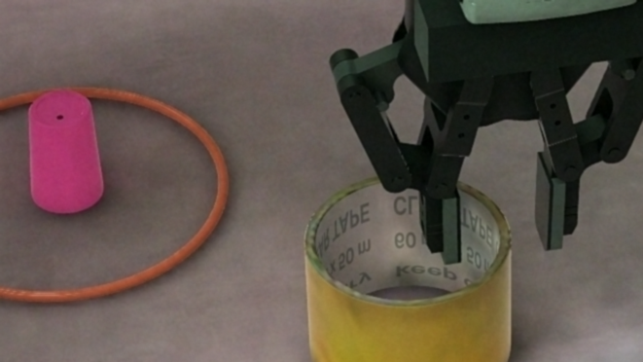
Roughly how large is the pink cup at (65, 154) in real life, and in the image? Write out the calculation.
Real size ~ 5.4 cm
Endpoints: (62, 90), (68, 212)
Size in the image = sqrt((68 - 62)**2 + (212 - 90)**2) = 122 px
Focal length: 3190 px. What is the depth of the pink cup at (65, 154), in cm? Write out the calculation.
Distance from the camera = focal length * real size / size in the image = 3190 * 5.4 / 122 = 141.2 cm
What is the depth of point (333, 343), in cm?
130.4
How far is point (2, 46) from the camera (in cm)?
150.2
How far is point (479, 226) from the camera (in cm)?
133.2
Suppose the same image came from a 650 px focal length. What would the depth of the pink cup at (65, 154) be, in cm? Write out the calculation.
Distance from the camera = focal length * real size / size in the image = 650 * 5.4 / 122 = 28.8 cm
